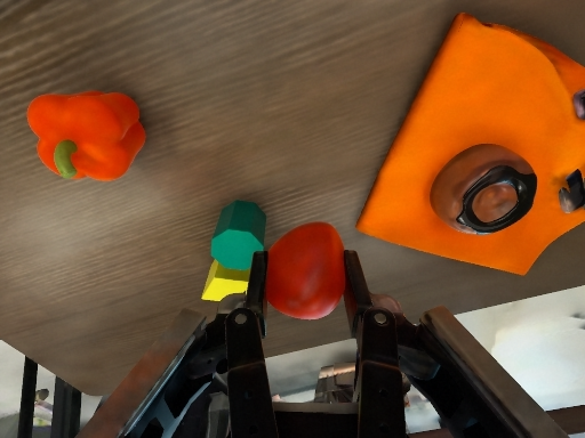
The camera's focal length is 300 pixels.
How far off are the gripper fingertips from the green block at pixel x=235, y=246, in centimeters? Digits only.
7.1
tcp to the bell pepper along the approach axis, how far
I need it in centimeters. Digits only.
3.2
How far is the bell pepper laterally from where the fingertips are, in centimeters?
10.5 to the left
